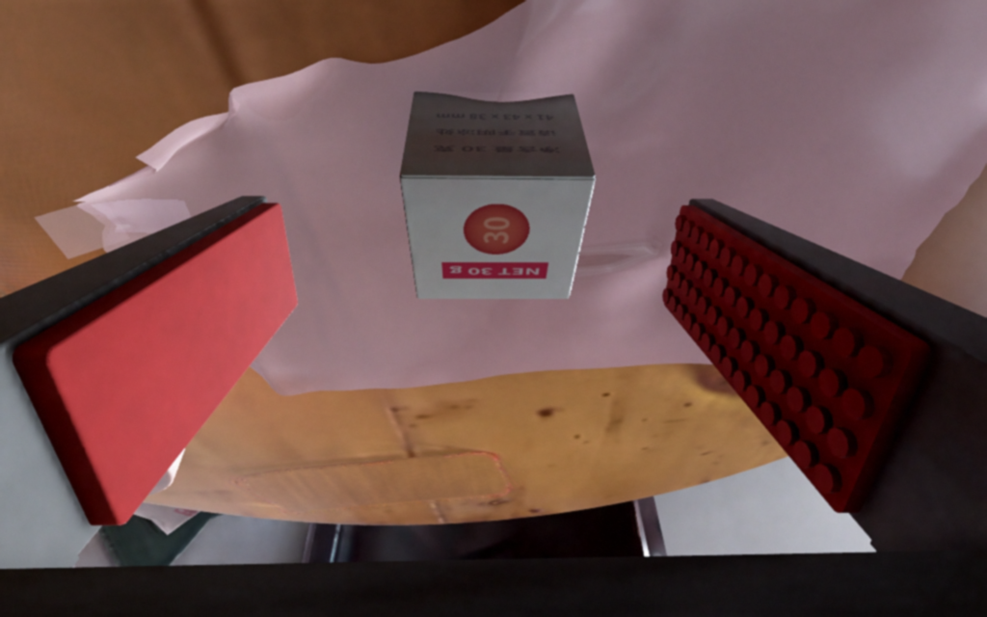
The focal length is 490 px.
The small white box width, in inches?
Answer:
I'd say 1.7 inches.
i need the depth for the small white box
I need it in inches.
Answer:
Roughly 4.4 inches from the viewpoint.
